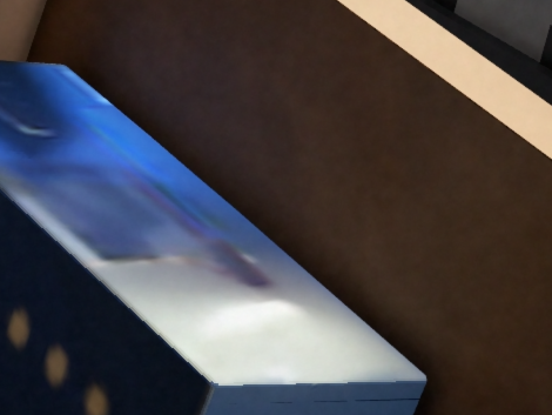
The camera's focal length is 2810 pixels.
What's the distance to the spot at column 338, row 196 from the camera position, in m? Close to 0.488 m.
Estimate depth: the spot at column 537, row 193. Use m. I'd say 0.451 m.
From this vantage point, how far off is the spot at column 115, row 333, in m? Looks like 0.450 m.
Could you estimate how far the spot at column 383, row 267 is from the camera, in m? The spot at column 383, row 267 sits about 0.478 m away.
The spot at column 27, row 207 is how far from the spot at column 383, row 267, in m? Somewhere around 0.061 m.
